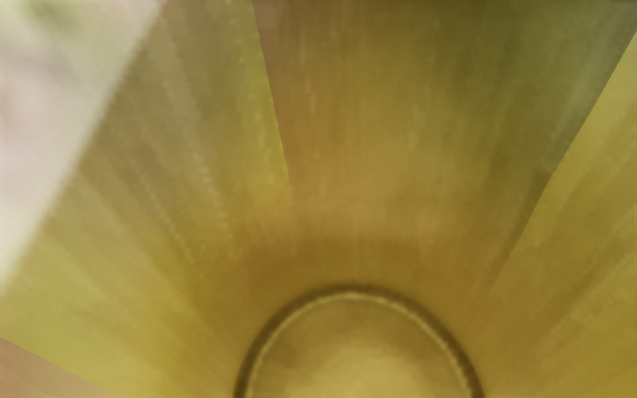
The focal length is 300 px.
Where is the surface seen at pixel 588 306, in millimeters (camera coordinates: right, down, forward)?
(55, 22, 60)

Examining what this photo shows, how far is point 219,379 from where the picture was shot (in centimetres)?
10.8

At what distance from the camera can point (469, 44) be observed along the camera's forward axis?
0.065 metres

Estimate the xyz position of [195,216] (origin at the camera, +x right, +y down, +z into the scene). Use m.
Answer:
(-0.035, 0.005, 0.084)

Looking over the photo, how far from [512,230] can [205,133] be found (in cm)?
8.4

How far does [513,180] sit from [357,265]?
8.1 cm

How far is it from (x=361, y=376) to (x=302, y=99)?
0.111 m

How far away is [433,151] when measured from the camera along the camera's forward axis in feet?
0.284

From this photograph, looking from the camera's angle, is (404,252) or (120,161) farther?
(404,252)

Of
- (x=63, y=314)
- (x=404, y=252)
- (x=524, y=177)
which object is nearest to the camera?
(x=63, y=314)

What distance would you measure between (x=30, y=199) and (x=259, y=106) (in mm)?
52

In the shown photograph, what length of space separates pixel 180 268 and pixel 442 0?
92 millimetres

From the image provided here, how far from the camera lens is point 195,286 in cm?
9.0

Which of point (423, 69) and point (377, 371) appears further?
point (377, 371)

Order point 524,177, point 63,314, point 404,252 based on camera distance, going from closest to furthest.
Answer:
point 63,314, point 524,177, point 404,252

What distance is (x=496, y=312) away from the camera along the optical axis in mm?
95

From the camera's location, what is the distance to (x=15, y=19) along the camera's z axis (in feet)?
0.142

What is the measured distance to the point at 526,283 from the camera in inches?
3.12

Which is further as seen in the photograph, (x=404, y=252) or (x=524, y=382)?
(x=404, y=252)

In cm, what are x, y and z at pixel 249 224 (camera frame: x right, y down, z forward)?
(-2.4, 0.9, 10.3)

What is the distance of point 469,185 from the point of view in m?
0.085

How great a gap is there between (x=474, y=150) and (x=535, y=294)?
0.040 m

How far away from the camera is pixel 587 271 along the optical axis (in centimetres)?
6.0
